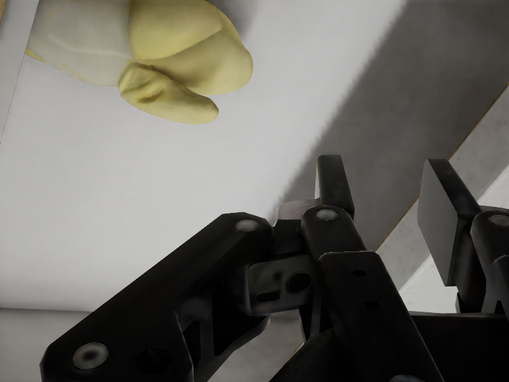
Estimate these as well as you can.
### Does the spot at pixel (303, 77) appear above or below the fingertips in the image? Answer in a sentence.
In the image, the spot at pixel (303, 77) is above the fingertips.

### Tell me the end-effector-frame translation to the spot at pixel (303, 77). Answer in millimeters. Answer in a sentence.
The hand-frame displacement from the fingertips to the spot at pixel (303, 77) is 15 millimeters left, 25 millimeters down and 226 millimeters forward.

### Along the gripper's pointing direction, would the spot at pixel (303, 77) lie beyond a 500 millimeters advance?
No.

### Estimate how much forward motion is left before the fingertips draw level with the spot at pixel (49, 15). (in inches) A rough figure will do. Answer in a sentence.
Measured along the approach axis, the fingertips are short of the spot at pixel (49, 15) by 4 inches.

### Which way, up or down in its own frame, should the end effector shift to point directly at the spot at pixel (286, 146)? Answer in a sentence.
In the gripper's frame, pointing straight at the spot at pixel (286, 146) requires the gripper to move down.

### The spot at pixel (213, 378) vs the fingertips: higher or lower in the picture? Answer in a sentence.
In the picture, the spot at pixel (213, 378) appears lower than the fingertips.

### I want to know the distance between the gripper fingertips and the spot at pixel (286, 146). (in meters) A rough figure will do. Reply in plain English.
Straight-line range from the fingertips to the spot at pixel (286, 146): 0.25 meters.

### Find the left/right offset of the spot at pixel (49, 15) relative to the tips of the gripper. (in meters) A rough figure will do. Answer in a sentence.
Compared with the fingertips, the spot at pixel (49, 15) sits off to the side by 0.14 meters left.

